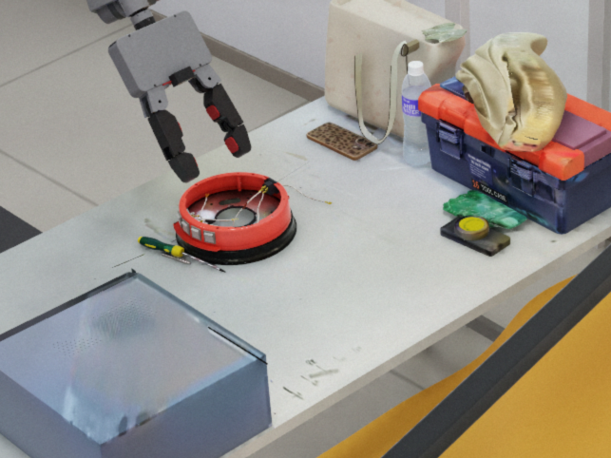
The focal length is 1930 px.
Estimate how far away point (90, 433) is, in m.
3.067
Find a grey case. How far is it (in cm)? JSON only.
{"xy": [152, 402], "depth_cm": 312.9}
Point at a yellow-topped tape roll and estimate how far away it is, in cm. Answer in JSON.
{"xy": [472, 228], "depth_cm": 372.3}
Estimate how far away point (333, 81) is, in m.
4.150
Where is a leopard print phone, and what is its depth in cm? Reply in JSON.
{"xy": [332, 132], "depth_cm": 409.6}
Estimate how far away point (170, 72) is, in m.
3.684
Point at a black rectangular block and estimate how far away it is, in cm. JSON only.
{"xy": [485, 246], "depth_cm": 370.1}
